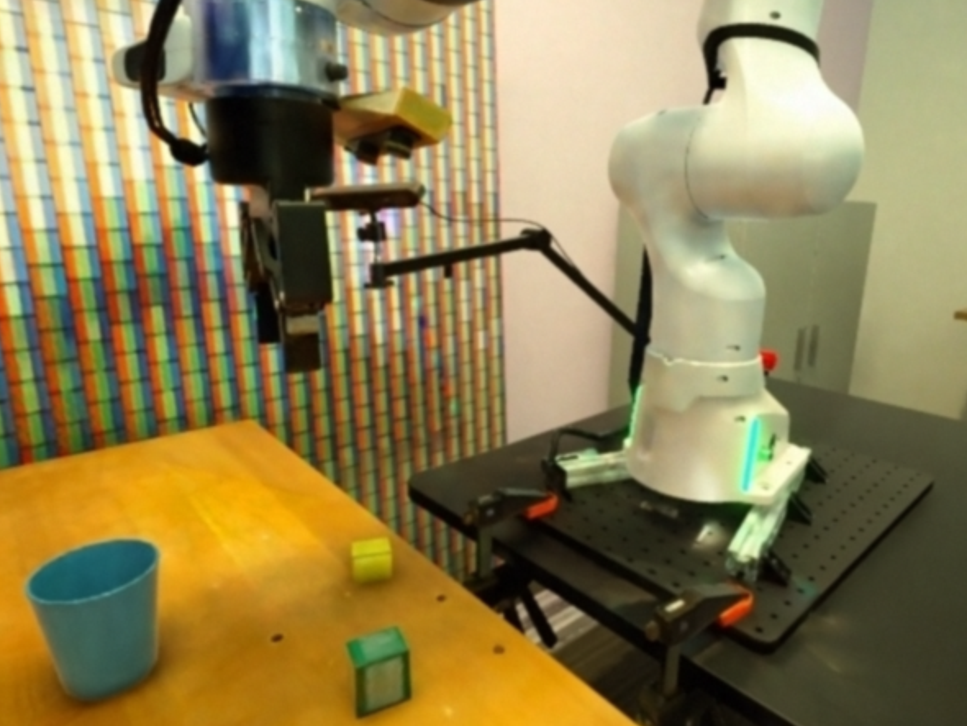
Side to side, the width of the green box at 390,672 is about 4.6 cm.
Physically, the blue cup at 104,617 is about 10.6 cm in length.
The Euclidean distance from the blue cup at 104,617 to the green box at 390,672 measures 19.0 cm.
